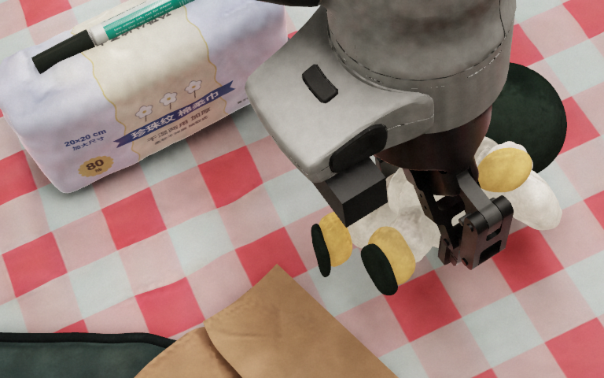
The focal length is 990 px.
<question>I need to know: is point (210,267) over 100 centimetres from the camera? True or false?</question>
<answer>false</answer>
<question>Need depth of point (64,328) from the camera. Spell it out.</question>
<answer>seventy-two centimetres</answer>
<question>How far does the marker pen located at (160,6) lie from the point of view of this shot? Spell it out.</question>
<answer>seventy-one centimetres</answer>
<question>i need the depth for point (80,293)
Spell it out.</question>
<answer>seventy-four centimetres</answer>
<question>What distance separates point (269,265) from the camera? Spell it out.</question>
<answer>seventy-three centimetres</answer>
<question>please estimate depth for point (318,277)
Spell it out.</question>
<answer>seventy-two centimetres</answer>
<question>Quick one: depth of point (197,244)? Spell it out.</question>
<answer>seventy-four centimetres</answer>
